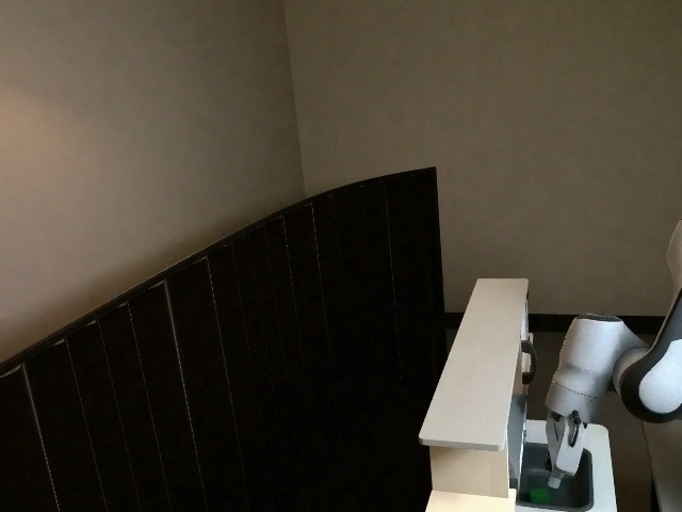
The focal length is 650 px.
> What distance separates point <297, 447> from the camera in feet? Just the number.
7.8
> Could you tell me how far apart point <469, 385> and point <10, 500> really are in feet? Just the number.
2.7
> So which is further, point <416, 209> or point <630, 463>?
point <416, 209>
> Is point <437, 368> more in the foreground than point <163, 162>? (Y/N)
N
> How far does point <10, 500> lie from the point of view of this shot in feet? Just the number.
3.7
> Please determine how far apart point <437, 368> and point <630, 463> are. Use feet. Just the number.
3.1
